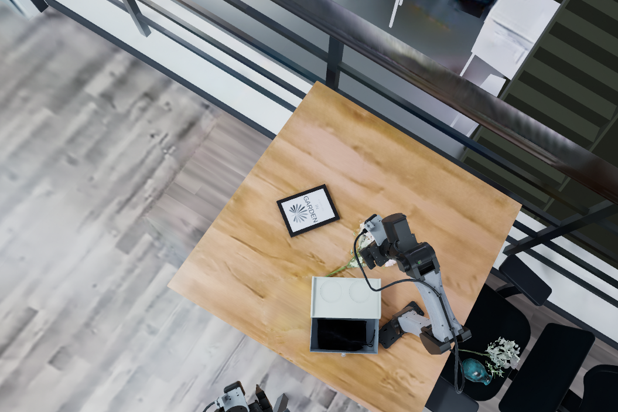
The 3D distance between the black drawstring pouch at [349, 340] and the teal vase at [477, 374] comes to 0.7 m.
The distance from the camera to the teal vase comes out to 1.6 m.
The black drawstring pouch measures 0.1 m across.
